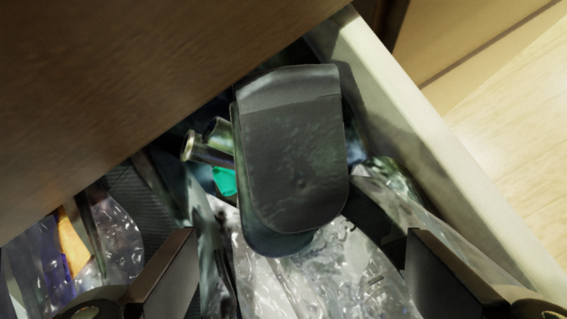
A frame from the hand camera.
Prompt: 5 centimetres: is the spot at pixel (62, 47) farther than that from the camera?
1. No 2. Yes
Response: 2

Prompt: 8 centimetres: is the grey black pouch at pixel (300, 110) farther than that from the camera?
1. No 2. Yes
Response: 2

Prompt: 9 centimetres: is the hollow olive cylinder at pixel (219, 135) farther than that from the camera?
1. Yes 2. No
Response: 1

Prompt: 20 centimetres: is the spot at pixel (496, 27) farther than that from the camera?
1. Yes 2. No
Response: 1

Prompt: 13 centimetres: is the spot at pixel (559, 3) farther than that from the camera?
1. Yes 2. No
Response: 1

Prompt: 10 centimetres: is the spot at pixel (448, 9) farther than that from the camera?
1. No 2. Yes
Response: 2

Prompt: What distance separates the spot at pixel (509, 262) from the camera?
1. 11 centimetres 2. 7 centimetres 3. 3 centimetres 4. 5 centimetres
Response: 1

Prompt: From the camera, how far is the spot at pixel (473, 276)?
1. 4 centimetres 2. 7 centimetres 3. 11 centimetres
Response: 2

